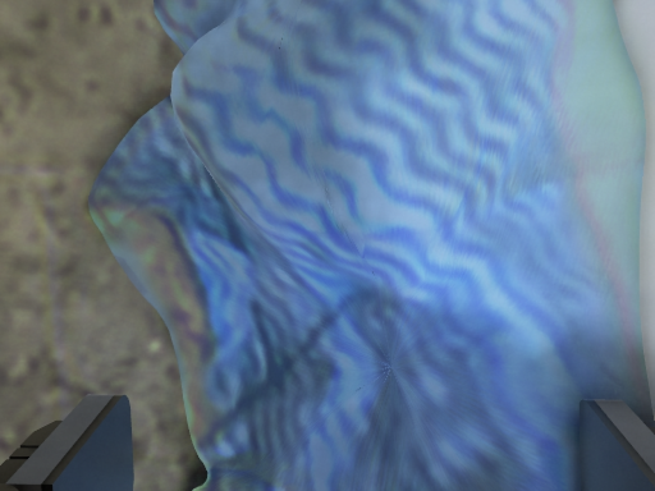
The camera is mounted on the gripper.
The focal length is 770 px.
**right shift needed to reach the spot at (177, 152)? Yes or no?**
No

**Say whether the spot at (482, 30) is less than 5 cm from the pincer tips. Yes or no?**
No

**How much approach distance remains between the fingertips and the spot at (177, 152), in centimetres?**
4.4 cm

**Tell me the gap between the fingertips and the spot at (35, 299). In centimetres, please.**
8.2 cm

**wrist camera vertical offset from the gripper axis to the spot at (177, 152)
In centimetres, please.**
5.1 cm up

